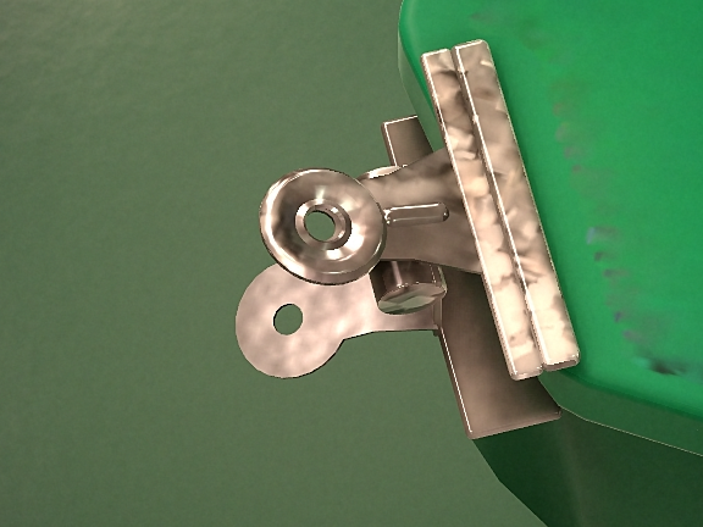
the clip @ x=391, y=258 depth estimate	672mm.
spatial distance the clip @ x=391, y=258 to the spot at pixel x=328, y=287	40mm.
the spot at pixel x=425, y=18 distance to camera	705mm.
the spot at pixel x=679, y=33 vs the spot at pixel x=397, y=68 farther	The spot at pixel x=397, y=68.
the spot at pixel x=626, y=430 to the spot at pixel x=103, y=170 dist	1026mm.
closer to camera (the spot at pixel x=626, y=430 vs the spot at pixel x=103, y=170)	The spot at pixel x=626, y=430.
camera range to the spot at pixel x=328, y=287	710mm.
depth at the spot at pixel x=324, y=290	710mm.
